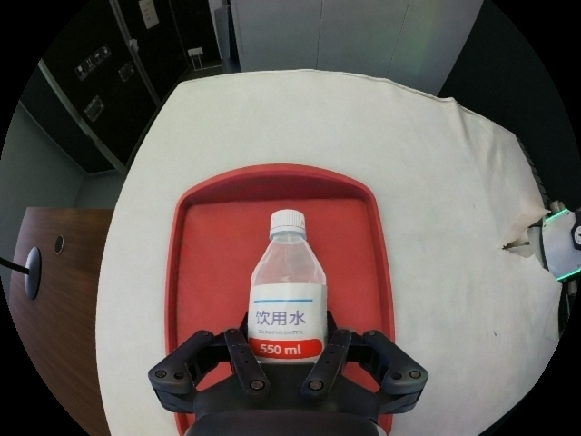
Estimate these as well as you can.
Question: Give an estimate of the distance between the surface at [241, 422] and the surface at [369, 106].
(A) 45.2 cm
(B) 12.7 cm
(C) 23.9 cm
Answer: A

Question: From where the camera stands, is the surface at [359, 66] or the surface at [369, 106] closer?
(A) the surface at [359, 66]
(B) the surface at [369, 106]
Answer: B

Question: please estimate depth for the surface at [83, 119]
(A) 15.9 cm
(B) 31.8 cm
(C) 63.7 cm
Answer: C

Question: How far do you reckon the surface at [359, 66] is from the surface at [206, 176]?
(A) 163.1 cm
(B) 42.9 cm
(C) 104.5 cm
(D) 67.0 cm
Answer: C

